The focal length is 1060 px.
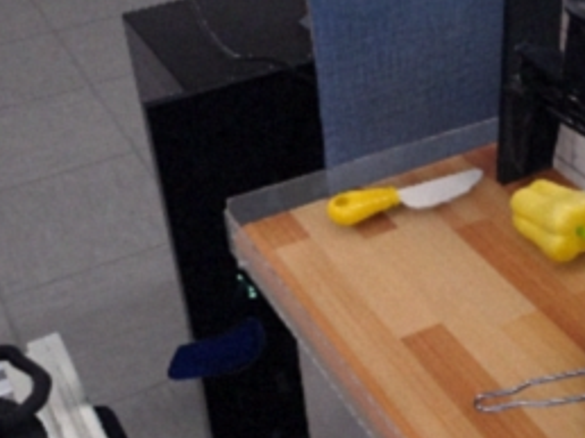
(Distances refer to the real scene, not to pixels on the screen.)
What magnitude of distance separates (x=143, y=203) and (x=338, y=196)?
1.062 metres

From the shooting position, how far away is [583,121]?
1.704ft

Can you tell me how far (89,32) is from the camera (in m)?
2.394

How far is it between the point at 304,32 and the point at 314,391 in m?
0.377

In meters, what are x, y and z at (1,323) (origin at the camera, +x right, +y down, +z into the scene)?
(-0.421, 0.152, 1.572)

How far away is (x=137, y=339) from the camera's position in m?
1.510

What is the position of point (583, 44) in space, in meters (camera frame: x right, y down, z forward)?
(0.137, -0.083, 0.492)

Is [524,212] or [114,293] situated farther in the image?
[114,293]

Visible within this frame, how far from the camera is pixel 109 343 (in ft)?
4.948

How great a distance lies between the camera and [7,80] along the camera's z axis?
2.234 m

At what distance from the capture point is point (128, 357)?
1.480 metres

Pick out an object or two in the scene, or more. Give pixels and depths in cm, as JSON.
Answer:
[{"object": "knife", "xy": [427, 191], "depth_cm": 79.1}, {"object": "yellow bell pepper", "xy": [558, 219], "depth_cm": 69.1}]

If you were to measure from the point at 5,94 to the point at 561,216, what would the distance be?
5.540ft

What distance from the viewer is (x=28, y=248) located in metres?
1.724

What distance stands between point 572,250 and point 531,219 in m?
0.035

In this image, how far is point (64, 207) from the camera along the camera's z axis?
5.946 ft

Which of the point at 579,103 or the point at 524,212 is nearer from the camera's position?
the point at 579,103
